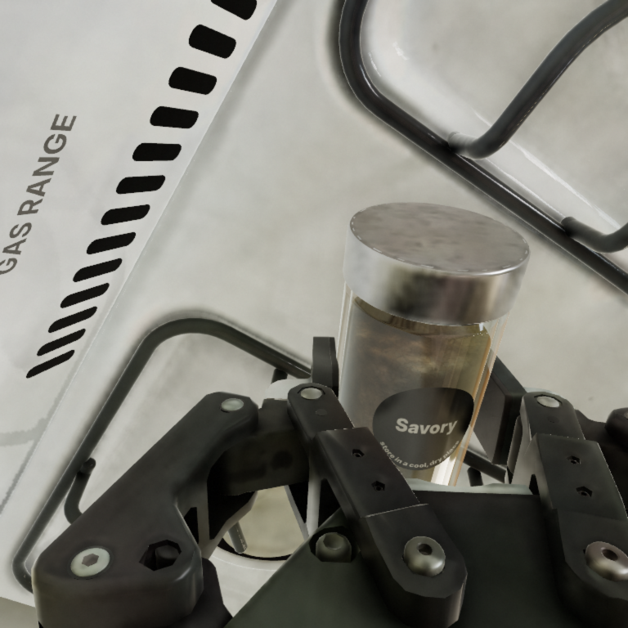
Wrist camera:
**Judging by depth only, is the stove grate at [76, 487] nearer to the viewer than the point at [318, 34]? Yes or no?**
no

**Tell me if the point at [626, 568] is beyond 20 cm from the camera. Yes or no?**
no

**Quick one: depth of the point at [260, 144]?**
17.8 cm

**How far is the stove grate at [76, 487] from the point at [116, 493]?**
18.8 cm

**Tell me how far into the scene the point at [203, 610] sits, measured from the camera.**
7.6 cm

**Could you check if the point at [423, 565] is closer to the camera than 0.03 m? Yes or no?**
no

